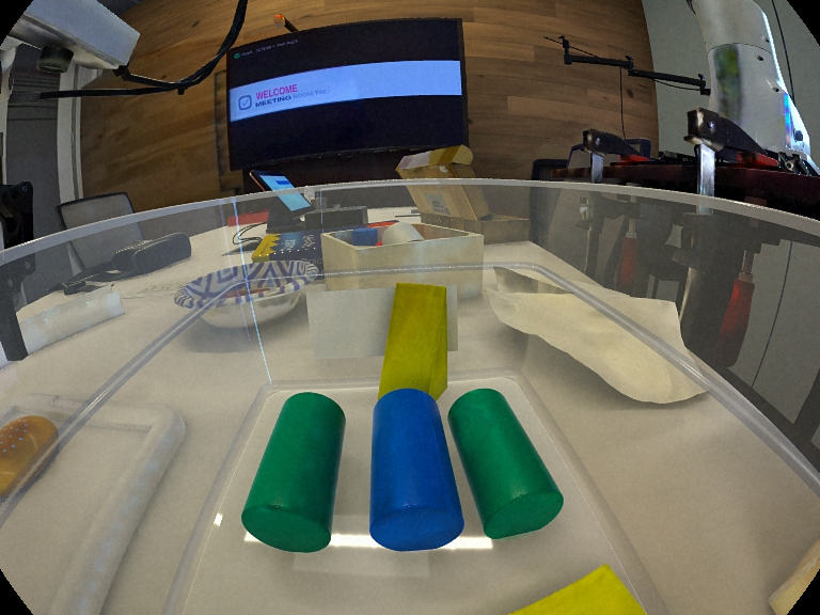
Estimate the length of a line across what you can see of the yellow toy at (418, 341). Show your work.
Real size ≈ 3.2 cm
Edges: (386, 341), (447, 342)
Apparent size = √((447 − 386)² + (342 − 341)²) = 61 px
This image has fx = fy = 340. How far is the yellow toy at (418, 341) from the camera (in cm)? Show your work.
Distance from the camera = focal length × real size / apparent size = 340 × 3.2 / 61 = 17.8 cm
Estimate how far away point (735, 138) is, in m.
0.158
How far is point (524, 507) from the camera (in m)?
0.087
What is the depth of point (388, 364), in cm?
17.3
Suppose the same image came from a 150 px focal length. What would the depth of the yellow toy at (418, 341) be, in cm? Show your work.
Distance from the camera = focal length × real size / apparent size = 150 × 3.2 / 61 = 7.9 cm
